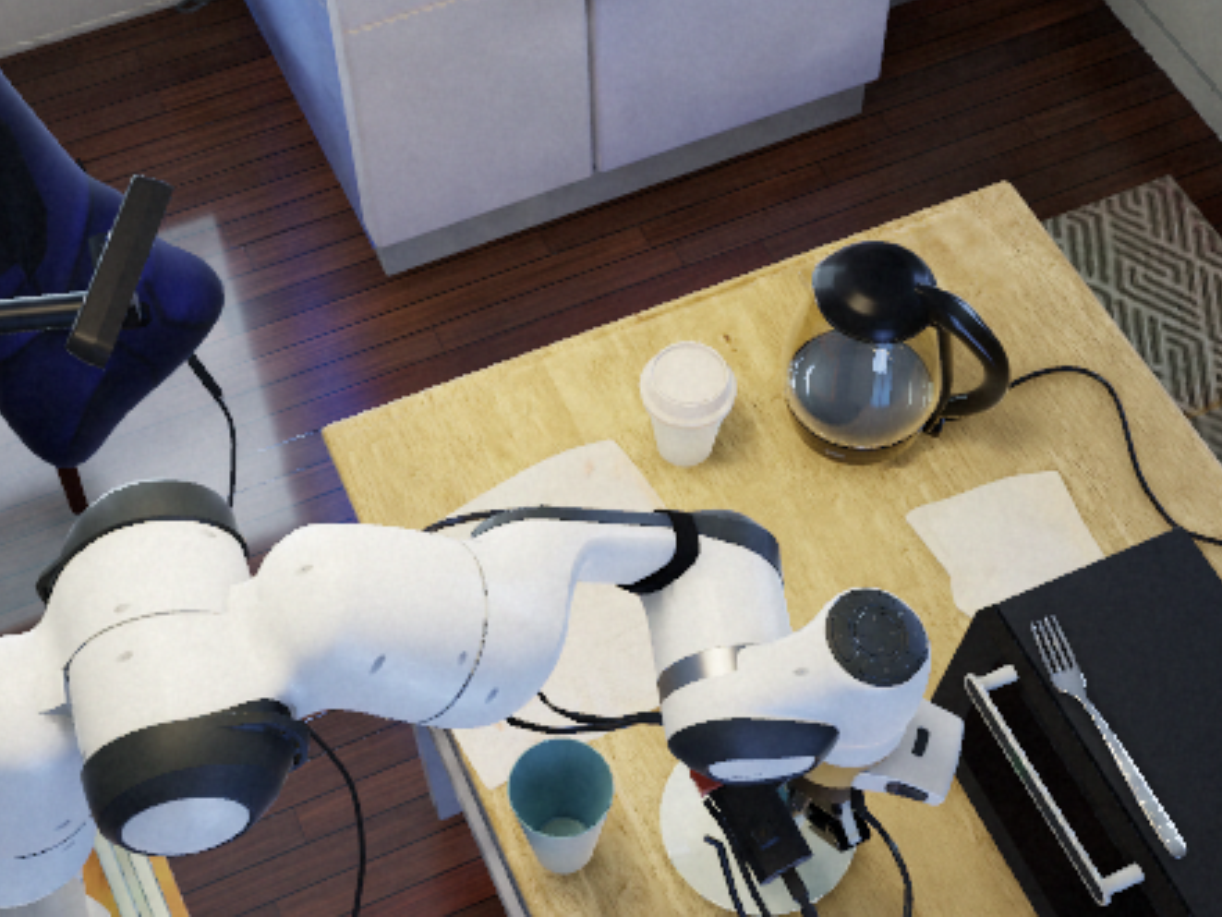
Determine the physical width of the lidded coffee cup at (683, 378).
Approximately 0.3ft.

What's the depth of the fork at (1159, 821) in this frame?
I'd estimate 4.9ft.

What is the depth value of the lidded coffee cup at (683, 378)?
6.0ft, roughly.

